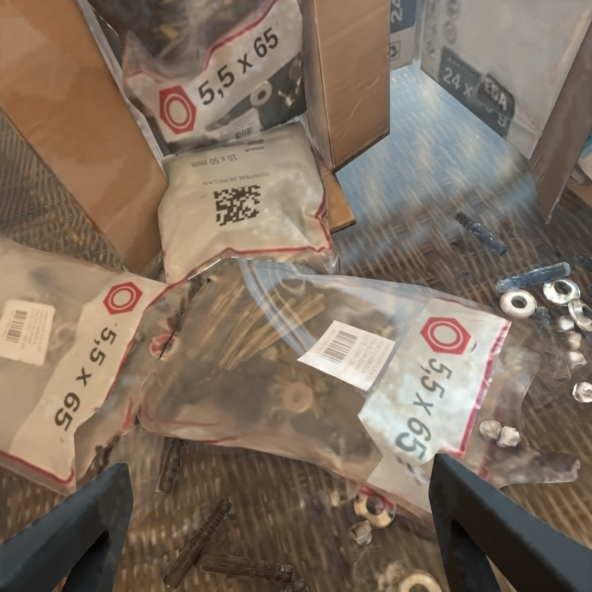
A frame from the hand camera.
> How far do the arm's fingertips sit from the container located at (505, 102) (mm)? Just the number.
391
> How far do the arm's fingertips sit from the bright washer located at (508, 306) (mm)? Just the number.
257
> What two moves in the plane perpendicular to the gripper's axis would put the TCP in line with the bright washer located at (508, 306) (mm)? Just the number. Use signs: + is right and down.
(158, 41)
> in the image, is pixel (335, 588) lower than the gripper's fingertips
yes
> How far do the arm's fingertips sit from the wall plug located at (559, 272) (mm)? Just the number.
292
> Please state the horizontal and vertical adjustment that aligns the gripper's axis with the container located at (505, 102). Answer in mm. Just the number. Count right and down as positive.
(190, -94)
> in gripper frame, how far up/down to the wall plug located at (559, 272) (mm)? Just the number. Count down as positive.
21
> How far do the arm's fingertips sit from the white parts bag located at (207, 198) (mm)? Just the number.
260
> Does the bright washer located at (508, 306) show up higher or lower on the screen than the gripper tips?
higher
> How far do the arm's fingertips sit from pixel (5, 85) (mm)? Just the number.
260
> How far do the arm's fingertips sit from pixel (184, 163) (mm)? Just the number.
316
